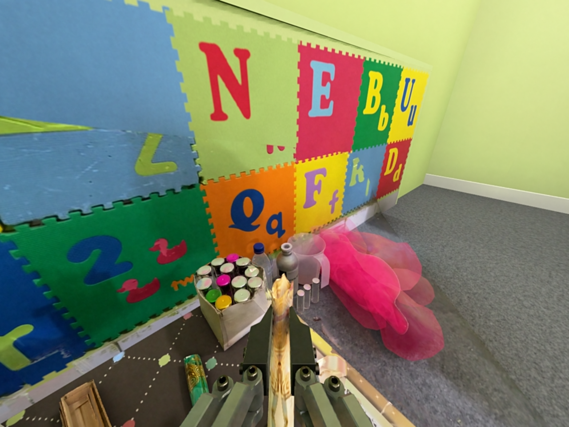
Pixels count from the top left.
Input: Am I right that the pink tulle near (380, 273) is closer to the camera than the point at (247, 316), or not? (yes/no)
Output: No.
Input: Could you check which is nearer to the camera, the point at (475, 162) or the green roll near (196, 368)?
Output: green roll near (196, 368)
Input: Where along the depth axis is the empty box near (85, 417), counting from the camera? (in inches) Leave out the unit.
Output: 8.3
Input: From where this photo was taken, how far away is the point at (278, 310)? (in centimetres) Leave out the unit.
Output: 14.9
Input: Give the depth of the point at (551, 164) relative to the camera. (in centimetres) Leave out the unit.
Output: 116.7
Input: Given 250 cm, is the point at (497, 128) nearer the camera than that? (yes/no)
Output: Yes.
